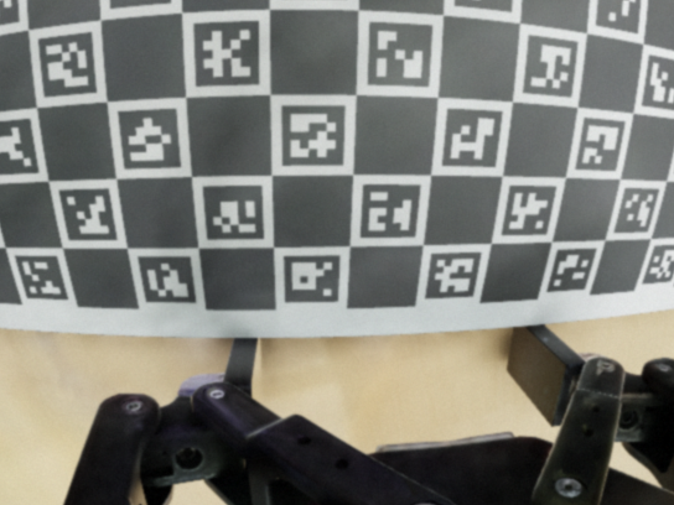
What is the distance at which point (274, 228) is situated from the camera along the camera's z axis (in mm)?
125

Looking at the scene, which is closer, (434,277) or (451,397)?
(434,277)

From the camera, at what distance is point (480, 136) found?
11.8 cm

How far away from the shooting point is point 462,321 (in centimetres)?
14.6

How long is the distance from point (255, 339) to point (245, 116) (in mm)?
66

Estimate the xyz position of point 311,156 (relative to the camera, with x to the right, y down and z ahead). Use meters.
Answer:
(-0.006, -0.023, 0.117)

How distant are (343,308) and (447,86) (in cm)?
6.7

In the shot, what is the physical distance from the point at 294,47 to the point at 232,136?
2.6 cm

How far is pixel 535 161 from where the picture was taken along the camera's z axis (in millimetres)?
123

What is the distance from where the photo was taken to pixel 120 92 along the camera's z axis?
10.5 centimetres

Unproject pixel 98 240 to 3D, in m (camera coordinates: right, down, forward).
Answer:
(-0.064, -0.003, 0.123)

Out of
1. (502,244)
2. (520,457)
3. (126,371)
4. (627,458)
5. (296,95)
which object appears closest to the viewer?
(520,457)

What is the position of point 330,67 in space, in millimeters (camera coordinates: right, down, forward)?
(-1, -42, 107)

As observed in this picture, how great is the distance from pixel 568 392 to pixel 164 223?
12.2cm

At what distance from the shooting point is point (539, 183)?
12.6cm

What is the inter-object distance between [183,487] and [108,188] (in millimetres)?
141

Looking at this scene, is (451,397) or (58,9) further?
(451,397)

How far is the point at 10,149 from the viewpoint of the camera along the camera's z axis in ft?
0.353

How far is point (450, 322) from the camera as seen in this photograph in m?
0.146

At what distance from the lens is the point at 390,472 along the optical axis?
3.01 inches

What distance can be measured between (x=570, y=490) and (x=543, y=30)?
10.2 cm

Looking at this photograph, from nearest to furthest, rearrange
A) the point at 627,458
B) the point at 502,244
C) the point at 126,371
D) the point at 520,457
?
the point at 520,457, the point at 502,244, the point at 126,371, the point at 627,458

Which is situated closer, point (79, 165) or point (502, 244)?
point (79, 165)
